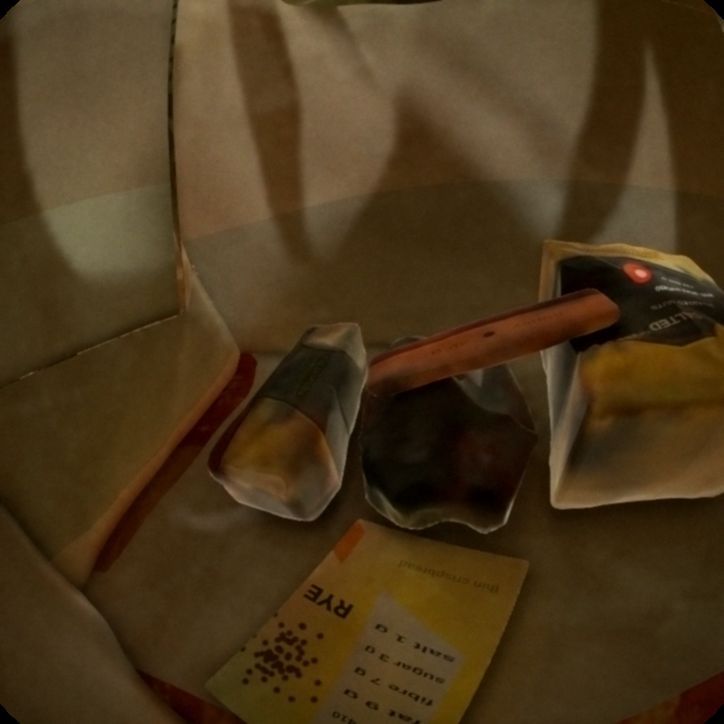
Input: Compute the depth of the flat packet near (409, 624) in camera coordinates. Use cm. Roughly is fine. Reply in plain English.
Output: The distance from the camera to the flat packet near (409, 624) comes out to 11 centimetres.
Input: If I'm looking through this camera, how far away is the surface at (419, 157), in cm? Roughly is fine. Reply in plain English.
Output: The range from the camera to the surface at (419, 157) is 23 centimetres.
Input: So which is further, the surface at (108, 510) or the surface at (130, 593)? Reply in plain English.
Output: Checking the surface at (108, 510) against the surface at (130, 593), the farther from the camera turns out to be the surface at (108, 510).
